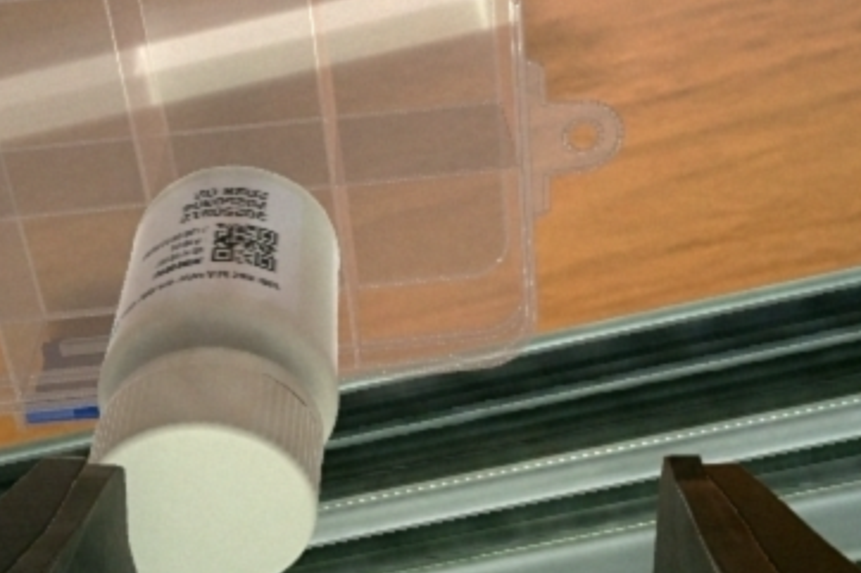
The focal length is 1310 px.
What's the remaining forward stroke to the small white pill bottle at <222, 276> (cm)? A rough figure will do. 5
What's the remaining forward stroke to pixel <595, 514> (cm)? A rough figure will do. 11
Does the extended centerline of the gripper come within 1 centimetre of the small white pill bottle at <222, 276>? No
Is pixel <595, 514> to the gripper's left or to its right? right
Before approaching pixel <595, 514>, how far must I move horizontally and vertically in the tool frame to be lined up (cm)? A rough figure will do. right by 4 and down by 11
